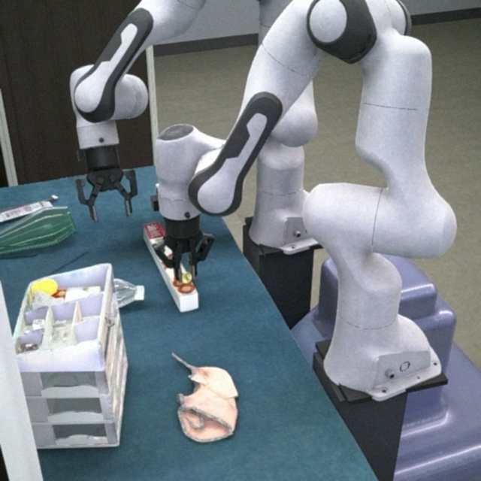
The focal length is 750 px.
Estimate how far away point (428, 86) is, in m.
1.19
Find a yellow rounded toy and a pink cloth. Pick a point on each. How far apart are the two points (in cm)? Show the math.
Yellow rounded toy: at (52, 286), depth ≈ 131.5 cm
Pink cloth: at (204, 410), depth ≈ 133.0 cm
Gap across the image ≈ 34.3 cm
Depth gap = 133.0 - 131.5 = 1.5 cm
Total distance = √(gap across the image² + depth gap²) = √(34.3² + 1.5²) = 34.3 cm
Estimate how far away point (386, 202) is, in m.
1.22
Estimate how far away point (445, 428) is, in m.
1.80
